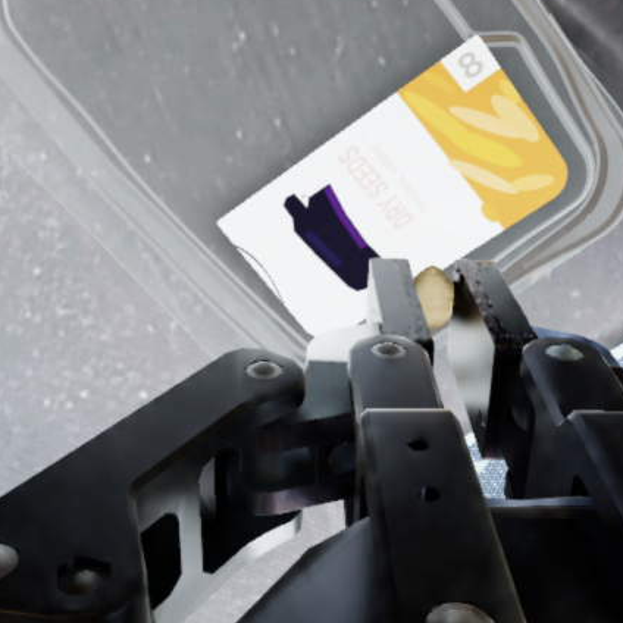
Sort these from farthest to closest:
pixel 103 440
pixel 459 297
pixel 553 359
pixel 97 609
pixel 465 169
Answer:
pixel 465 169 → pixel 459 297 → pixel 553 359 → pixel 103 440 → pixel 97 609

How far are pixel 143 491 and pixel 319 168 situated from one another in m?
0.156

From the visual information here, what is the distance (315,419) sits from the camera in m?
0.121

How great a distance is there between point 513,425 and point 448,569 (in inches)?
2.39

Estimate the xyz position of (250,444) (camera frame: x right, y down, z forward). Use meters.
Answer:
(-0.009, 0.018, 0.121)

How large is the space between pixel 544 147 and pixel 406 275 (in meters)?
0.098

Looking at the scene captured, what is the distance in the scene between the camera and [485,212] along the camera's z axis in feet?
0.807

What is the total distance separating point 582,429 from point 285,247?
0.157 m

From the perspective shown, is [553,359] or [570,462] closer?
[570,462]

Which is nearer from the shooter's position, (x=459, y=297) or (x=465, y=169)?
(x=459, y=297)

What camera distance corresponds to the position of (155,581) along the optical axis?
0.111 m

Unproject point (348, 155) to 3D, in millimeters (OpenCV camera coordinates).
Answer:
(10, -43, 239)

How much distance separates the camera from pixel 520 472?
0.134 metres

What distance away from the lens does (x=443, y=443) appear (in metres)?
0.099

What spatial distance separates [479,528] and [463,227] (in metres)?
0.170

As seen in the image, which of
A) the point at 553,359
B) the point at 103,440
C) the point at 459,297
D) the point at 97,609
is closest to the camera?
the point at 97,609

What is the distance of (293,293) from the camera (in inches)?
10.16

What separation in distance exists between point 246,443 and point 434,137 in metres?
0.140

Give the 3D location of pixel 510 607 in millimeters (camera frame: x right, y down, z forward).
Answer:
(17, 26, 77)

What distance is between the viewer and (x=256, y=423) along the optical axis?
0.380 ft

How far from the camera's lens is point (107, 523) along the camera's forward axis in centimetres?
9.2

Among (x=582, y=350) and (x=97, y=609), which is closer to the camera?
(x=97, y=609)

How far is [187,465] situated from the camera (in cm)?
10.5
